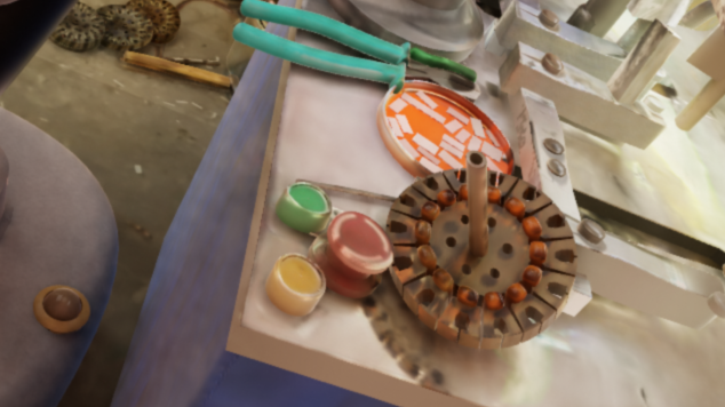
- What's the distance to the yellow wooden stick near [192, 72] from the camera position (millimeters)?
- 1760 millimeters
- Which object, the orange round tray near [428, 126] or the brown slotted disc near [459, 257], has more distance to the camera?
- The orange round tray
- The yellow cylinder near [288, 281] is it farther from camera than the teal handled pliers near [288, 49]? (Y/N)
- N
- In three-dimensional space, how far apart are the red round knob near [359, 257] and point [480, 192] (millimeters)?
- 74 millimeters
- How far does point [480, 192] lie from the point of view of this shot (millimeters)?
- 460 millimeters
